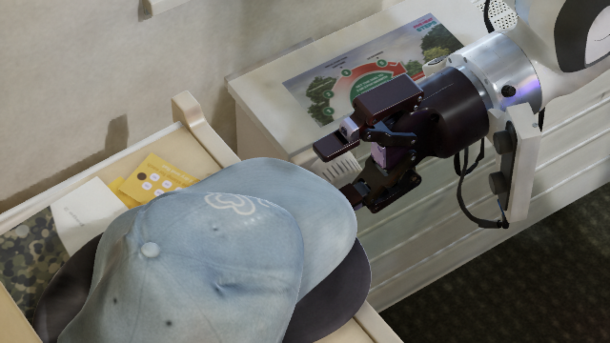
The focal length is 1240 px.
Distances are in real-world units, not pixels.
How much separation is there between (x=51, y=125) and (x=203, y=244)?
0.343 metres

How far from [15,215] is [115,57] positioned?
8.02 inches

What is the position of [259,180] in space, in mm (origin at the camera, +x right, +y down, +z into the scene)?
(-40, 8, 1105)

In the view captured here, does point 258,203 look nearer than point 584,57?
Yes

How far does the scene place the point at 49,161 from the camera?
51.09 inches

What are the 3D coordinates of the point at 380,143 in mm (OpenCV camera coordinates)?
(67, -25, 1096)

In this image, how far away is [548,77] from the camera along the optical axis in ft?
3.749

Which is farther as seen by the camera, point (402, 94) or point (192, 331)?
point (402, 94)

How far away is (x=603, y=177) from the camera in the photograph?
1824 mm

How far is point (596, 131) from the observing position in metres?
1.698

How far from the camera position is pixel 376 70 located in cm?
137.4

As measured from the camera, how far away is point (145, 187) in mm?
1155

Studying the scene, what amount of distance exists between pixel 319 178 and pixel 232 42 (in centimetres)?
26.5

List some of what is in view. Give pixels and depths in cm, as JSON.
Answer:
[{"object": "open drawer", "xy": [193, 152], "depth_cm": 118.5}]

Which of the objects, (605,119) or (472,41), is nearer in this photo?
(472,41)

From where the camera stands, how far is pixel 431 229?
1614 millimetres

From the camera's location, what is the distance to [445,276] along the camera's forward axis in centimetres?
194.4

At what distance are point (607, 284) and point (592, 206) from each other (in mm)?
153
